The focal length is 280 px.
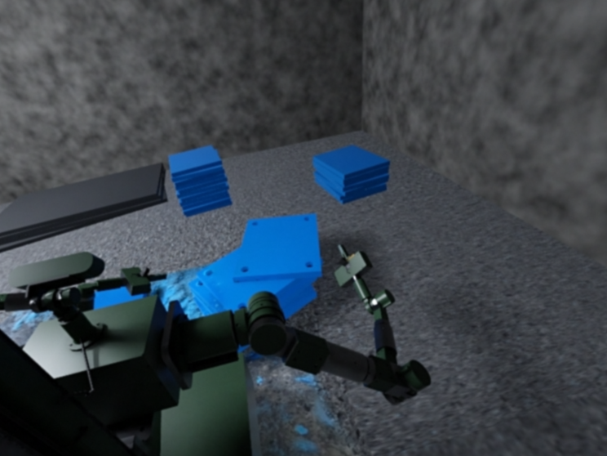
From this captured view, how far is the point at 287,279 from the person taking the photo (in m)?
1.32

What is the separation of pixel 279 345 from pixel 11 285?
530mm

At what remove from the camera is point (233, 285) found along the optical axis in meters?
1.32

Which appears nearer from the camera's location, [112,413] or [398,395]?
[112,413]

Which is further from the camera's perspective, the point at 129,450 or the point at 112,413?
the point at 112,413

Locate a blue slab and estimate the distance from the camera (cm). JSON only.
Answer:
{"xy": [285, 243], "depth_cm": 149.4}

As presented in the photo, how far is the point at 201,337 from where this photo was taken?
1.989 feet

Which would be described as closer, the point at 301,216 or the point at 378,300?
the point at 378,300

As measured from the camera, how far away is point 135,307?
2.025ft

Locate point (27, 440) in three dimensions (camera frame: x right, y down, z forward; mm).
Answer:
(-368, 285, 348)

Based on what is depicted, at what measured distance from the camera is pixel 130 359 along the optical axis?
1.687ft

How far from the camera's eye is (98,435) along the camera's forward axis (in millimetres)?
441

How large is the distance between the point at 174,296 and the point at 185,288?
0.08 metres

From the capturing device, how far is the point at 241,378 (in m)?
0.91

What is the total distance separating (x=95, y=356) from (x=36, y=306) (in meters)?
0.14

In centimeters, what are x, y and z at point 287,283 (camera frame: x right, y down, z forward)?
(-7.8, 26.5, 129.7)

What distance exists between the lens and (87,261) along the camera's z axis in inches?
20.13

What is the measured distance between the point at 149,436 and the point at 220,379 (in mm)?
337
